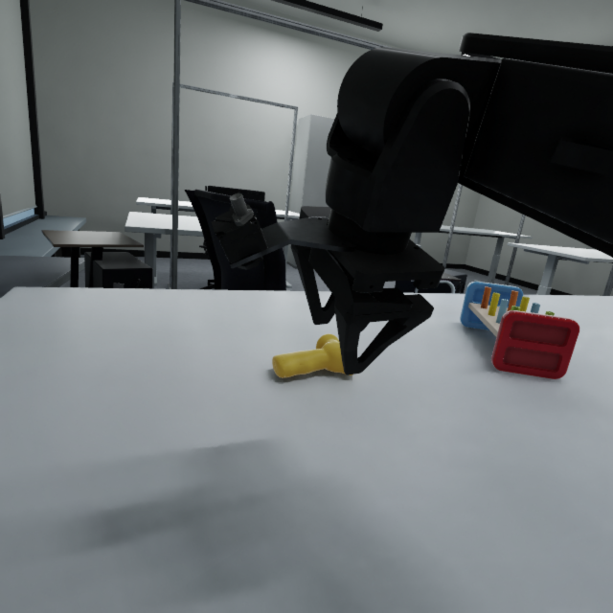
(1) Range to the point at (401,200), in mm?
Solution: 224
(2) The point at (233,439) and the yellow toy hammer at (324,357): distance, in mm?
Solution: 183
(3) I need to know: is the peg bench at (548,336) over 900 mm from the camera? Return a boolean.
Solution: False
